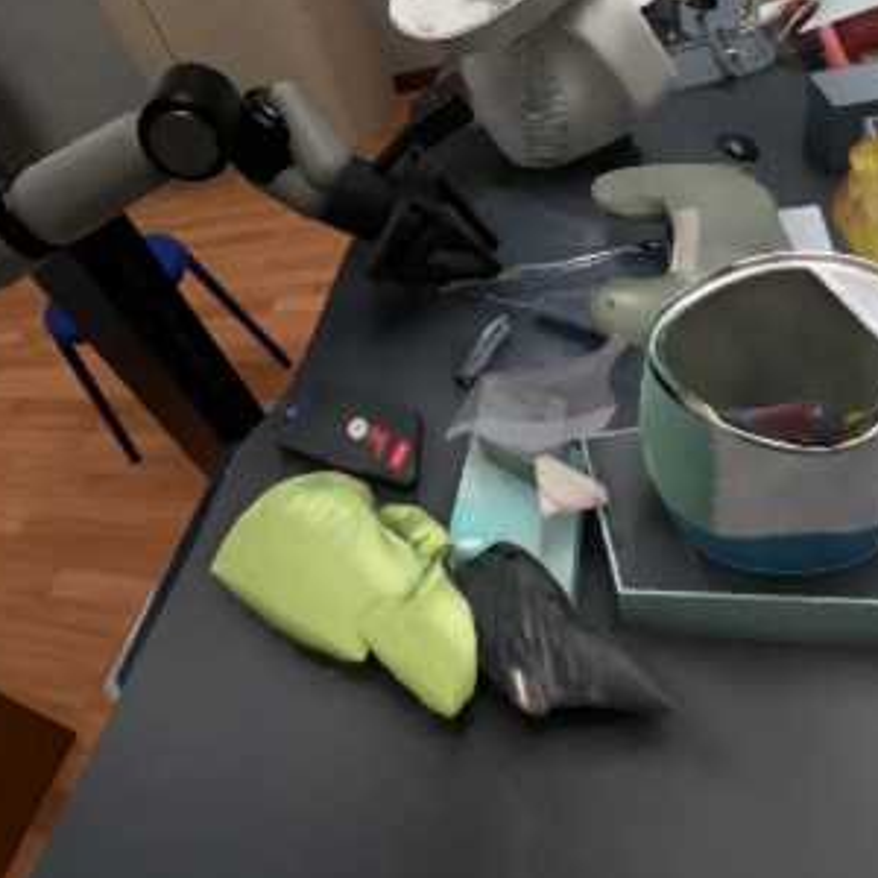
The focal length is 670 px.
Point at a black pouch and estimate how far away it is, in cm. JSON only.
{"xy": [519, 601], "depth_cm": 32.5}
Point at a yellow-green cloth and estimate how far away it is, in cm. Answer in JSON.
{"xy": [299, 554], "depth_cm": 38.5}
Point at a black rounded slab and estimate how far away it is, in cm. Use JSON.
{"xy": [305, 434], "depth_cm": 48.1}
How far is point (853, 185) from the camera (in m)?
0.320
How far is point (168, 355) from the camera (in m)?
0.906
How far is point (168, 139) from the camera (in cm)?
44.8
